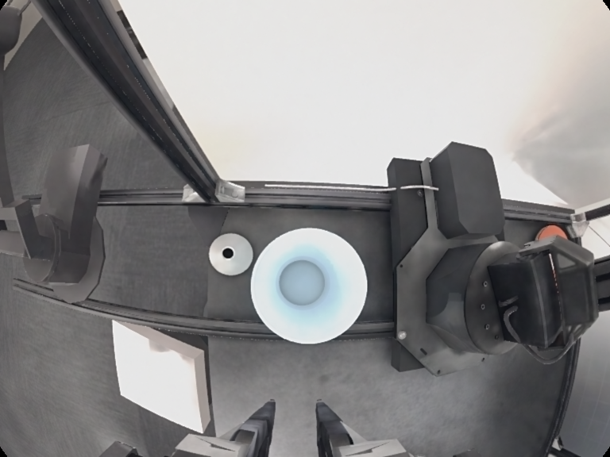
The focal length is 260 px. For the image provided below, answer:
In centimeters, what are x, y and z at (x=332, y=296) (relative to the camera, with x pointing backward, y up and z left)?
(-27.6, -7.5, -3.0)

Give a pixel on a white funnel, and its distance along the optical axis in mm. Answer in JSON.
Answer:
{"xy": [233, 240], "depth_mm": 306}

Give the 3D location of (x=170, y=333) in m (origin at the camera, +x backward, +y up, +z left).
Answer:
(-0.380, -0.182, 0.233)

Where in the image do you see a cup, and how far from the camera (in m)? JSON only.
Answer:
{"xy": [319, 296], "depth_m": 0.310}

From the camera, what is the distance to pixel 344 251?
0.222 meters

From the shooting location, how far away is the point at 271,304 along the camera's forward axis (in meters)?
0.238

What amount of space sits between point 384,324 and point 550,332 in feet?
0.637

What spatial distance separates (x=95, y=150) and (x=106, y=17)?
30.2 cm

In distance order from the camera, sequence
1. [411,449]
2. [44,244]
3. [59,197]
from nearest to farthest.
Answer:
[44,244] < [59,197] < [411,449]

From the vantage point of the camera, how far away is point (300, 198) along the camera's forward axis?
12.60 inches

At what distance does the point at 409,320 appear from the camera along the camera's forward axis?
0.881 ft

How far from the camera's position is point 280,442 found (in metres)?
0.271

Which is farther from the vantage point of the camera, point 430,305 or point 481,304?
point 430,305

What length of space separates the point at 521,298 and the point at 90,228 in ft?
1.688

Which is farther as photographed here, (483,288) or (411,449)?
(411,449)

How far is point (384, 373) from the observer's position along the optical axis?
0.983 feet

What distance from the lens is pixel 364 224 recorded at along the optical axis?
1.098 feet

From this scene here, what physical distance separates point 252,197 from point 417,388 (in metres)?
0.351

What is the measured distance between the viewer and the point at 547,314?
0.145 metres
